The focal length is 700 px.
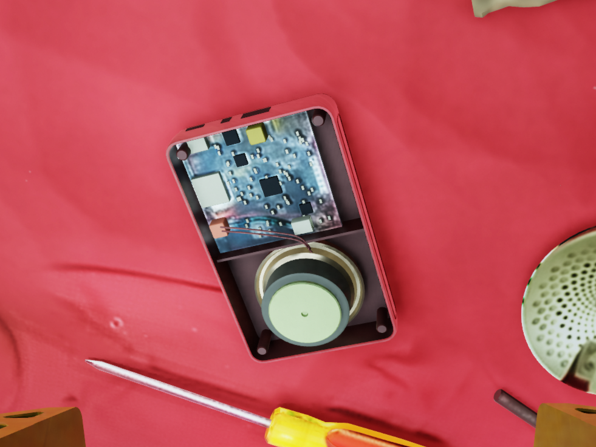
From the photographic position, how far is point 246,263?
12.27 inches

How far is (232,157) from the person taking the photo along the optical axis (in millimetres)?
282

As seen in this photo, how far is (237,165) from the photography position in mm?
282

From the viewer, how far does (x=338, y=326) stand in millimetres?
296

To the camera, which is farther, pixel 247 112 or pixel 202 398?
pixel 202 398

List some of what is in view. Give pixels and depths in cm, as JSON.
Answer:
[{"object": "small dark screwdriver", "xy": [517, 409], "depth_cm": 32.9}, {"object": "open red housing", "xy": [275, 178], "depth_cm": 28.2}, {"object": "small round speaker", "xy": [315, 301], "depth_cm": 28.9}]

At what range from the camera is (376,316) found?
1.018ft

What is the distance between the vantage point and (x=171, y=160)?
0.28 m

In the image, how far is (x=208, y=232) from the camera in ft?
0.98

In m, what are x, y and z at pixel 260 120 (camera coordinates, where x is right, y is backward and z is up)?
(-0.014, -0.264, 0.039)

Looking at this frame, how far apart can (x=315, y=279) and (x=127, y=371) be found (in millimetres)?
122

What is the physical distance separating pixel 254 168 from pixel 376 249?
6.1 centimetres

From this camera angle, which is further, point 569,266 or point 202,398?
point 202,398

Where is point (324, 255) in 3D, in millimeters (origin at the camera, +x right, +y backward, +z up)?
(11, -297, -14)

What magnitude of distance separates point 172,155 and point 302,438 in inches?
6.03

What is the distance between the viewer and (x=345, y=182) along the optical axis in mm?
288

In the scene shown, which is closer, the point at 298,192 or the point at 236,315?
the point at 298,192

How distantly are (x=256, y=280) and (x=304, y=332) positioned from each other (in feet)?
0.11
